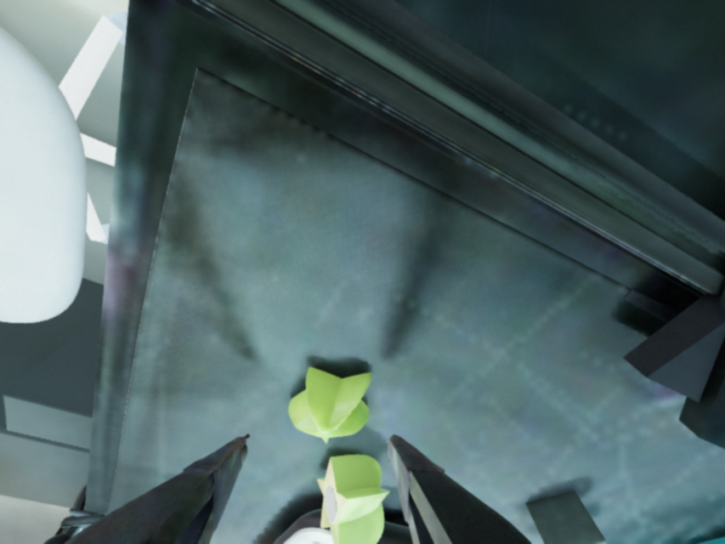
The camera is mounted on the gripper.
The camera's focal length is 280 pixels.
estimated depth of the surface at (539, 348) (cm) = 15.2
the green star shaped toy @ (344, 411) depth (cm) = 13.7
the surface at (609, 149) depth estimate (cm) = 8.9
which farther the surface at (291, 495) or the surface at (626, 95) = surface at (291, 495)
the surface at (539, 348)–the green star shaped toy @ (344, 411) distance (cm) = 10.4
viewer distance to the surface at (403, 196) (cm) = 10.9
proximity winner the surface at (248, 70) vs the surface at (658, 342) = surface at (248, 70)
